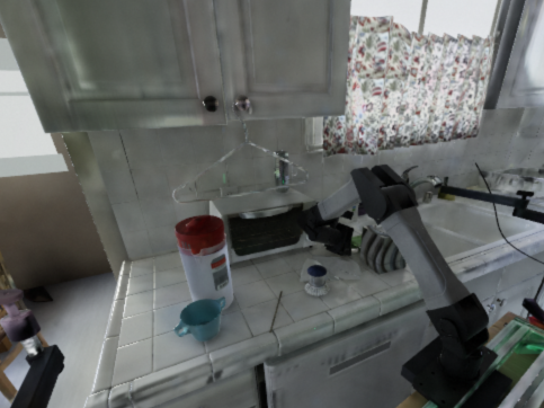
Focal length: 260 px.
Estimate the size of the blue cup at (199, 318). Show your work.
Actual size ≈ 9.9 cm
Edge pixels: (194, 339), (204, 298)
Size in the image = √((204 − 194)² + (339 − 298)²) = 42 px
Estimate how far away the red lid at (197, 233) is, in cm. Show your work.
Actual size ≈ 11.4 cm
Edge pixels: (178, 240), (224, 225)
Size in the image = √((224 − 178)² + (240 − 225)²) = 48 px
Distance = focal length × actual size ÷ size in the image = 260 × 11.4 ÷ 48 = 61.8 cm
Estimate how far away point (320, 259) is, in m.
0.92
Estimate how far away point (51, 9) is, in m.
0.49
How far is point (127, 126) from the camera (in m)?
0.60
